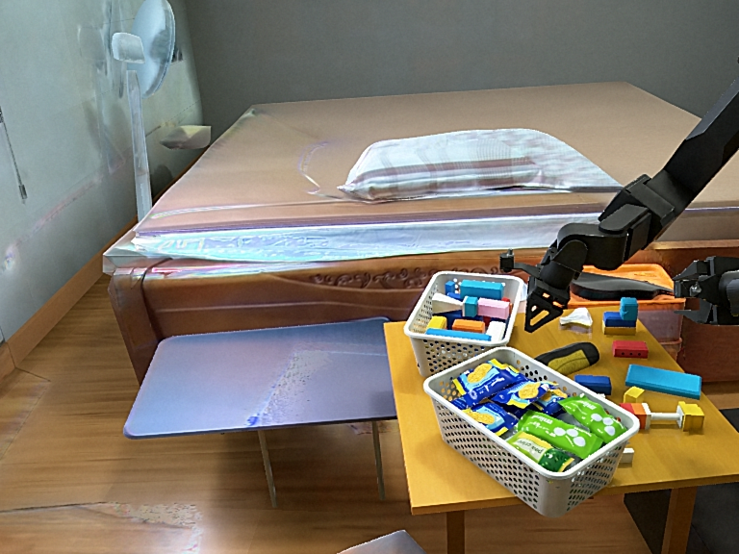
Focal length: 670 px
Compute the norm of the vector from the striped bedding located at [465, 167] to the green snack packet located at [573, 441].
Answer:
1.174 metres.
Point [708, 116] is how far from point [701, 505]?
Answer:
0.760 metres.
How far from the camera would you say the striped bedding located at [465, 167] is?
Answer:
2.017 metres.
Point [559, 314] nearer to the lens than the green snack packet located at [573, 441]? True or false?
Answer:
False.
